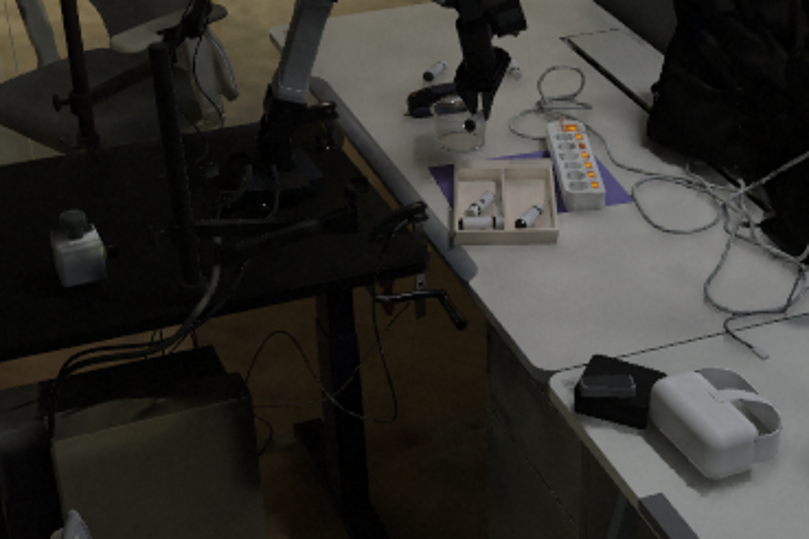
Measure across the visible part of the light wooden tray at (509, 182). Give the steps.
Actual size ≈ 18.5 cm
Edge pixels: (453, 201), (554, 201)
Size in pixels = 554 - 453 = 101 px
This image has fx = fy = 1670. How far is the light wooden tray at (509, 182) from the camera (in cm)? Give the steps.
Distance from the camera = focal length × actual size / size in pixels = 1670 × 18.5 / 101 = 305.9 cm
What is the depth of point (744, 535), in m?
2.243
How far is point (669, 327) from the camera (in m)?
2.704
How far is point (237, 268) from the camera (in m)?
2.781
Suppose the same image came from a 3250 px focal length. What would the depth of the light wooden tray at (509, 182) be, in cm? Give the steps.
Distance from the camera = focal length × actual size / size in pixels = 3250 × 18.5 / 101 = 595.3 cm
